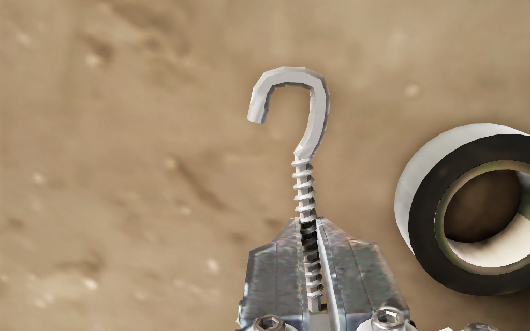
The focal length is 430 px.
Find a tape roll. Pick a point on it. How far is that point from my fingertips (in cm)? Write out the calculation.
Where the fingertips would meet: at (306, 223), depth: about 13.8 cm
Tape roll: at (477, 274), depth: about 14.9 cm
Forward = object depth - fingertip depth = 14.9 - 13.8 = 1.1 cm
Right of the fingertips: about 6.0 cm
Down from the fingertips: about 1.9 cm
Straight-line distance = sqrt(forward^2 + right^2 + down^2) = sqrt(1.1^2 + 6.0^2 + 1.9^2) = 6.4 cm
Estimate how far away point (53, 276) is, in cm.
17.6
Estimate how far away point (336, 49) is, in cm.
14.8
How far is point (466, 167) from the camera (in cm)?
13.9
